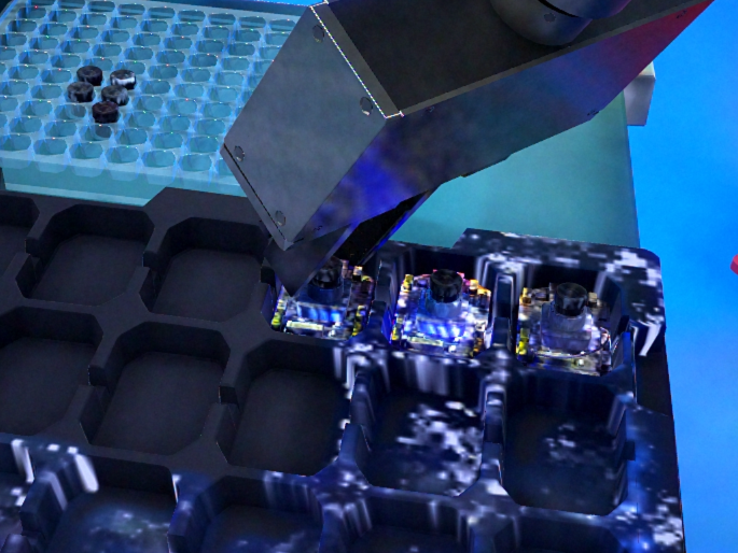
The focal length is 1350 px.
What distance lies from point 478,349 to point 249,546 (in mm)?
141

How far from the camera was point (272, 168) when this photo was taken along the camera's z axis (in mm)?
442

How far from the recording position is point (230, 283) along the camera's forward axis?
0.61 metres

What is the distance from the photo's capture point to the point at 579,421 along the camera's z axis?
55.1 cm

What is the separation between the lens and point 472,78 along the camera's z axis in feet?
1.36

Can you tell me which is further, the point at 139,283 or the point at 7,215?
the point at 7,215

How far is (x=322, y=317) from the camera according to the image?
58.5cm

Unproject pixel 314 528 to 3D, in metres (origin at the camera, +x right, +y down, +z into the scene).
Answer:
(-0.020, 0.092, 0.492)

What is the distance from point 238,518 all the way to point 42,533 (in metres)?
0.07

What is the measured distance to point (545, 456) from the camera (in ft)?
1.75

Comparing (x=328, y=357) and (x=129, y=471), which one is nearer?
(x=129, y=471)

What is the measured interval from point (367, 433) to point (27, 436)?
0.13 meters

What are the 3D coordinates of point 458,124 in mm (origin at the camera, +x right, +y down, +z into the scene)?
(29, -49, 438)

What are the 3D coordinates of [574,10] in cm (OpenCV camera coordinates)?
(6.3, -8.1, 41.3)

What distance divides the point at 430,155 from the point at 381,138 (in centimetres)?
5.4

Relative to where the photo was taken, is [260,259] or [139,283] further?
[260,259]

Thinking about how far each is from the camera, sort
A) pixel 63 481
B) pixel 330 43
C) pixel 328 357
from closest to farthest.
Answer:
pixel 330 43 → pixel 63 481 → pixel 328 357

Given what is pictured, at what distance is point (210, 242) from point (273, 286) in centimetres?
4.7

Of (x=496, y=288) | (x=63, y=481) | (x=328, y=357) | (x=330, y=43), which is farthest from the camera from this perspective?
(x=496, y=288)

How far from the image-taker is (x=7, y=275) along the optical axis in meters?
0.58

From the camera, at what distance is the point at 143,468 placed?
1.625 feet

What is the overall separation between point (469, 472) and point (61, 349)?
179 millimetres

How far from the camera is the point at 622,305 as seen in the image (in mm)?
591
